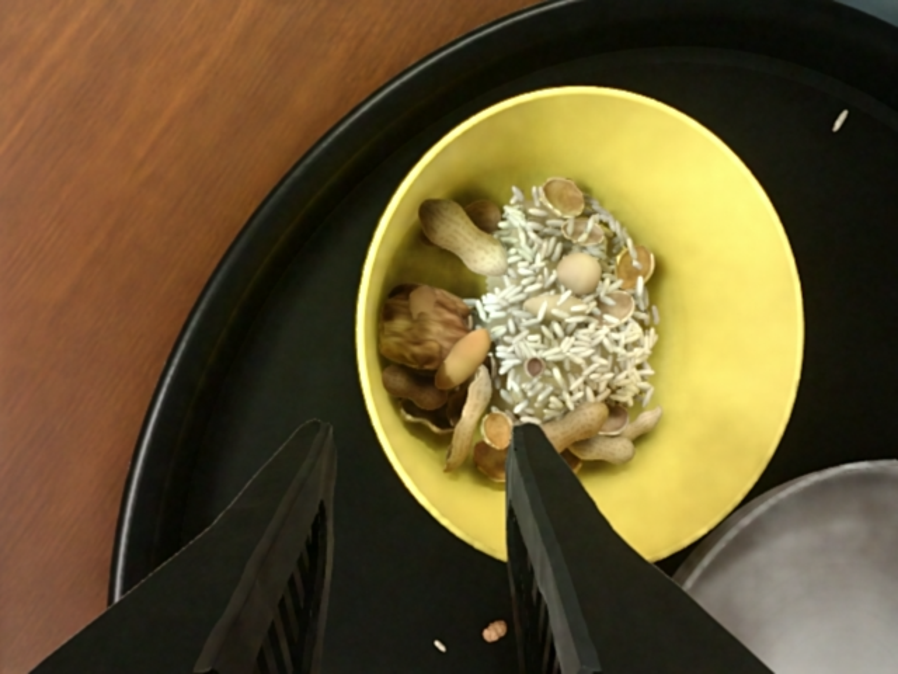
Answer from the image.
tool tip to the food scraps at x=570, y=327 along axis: 9 cm
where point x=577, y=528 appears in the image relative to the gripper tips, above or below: Below
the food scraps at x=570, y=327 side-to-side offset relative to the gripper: 4 cm to the right
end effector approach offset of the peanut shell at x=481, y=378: 7 cm
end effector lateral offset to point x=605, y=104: 4 cm to the right
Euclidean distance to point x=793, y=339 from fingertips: 13 cm
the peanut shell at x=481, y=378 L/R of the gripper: Right
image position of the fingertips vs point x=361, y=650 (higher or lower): Higher
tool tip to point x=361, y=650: 12 cm
